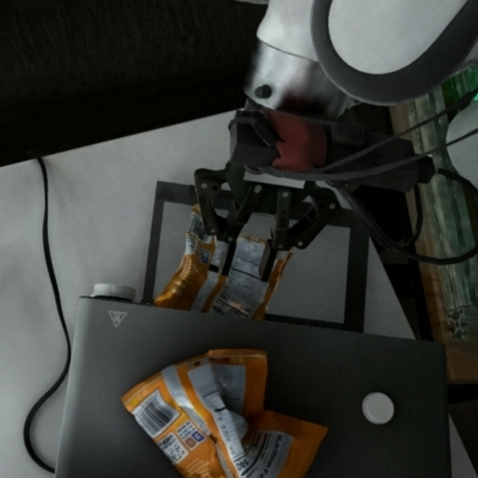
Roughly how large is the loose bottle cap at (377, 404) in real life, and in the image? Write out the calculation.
Physical size ~ 2.8 cm
Edges: (377, 392), (377, 424)
Size in pixels = 424 - 392 = 32 px
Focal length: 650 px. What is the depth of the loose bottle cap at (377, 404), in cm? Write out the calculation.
Depth = focal length * physical size / size in pixels = 650 * 2.8 / 32 = 56.9 cm
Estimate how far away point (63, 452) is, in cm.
54.4
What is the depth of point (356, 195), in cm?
114.5
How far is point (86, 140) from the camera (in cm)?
168.7
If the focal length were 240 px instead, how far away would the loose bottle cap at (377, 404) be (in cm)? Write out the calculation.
Depth = focal length * physical size / size in pixels = 240 * 2.8 / 32 = 21.0 cm
